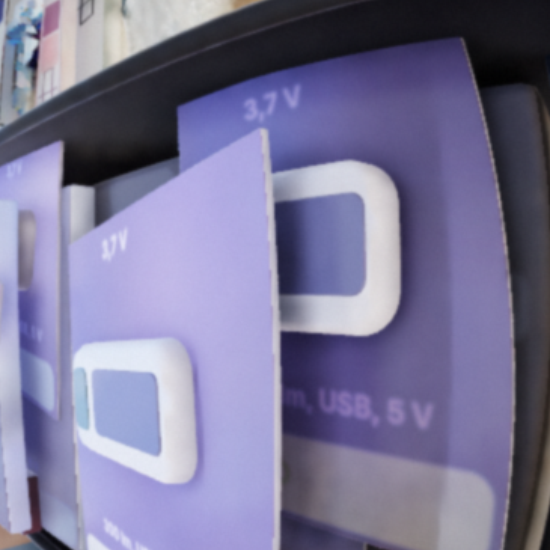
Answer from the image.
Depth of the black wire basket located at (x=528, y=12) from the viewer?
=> In this image, the depth of the black wire basket located at (x=528, y=12) is roughly 11.3cm.
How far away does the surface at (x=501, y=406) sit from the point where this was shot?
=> In camera coordinates, the surface at (x=501, y=406) has a depth of 12.5cm.
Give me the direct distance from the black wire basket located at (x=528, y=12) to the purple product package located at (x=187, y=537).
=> The distance separating the black wire basket located at (x=528, y=12) and the purple product package located at (x=187, y=537) is roughly 19.6cm.
